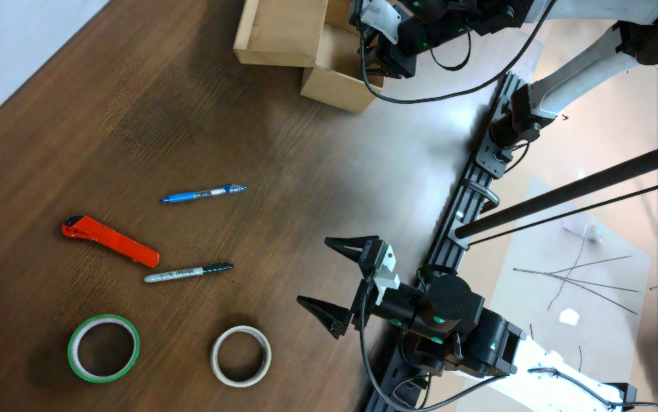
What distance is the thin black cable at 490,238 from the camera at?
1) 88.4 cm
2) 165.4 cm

1

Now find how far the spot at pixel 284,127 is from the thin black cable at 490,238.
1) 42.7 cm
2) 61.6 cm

1

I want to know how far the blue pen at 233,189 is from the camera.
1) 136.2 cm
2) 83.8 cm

2

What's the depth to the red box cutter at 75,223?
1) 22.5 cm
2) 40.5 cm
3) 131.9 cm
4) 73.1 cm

4

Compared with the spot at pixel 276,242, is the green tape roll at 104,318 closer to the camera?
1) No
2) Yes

2

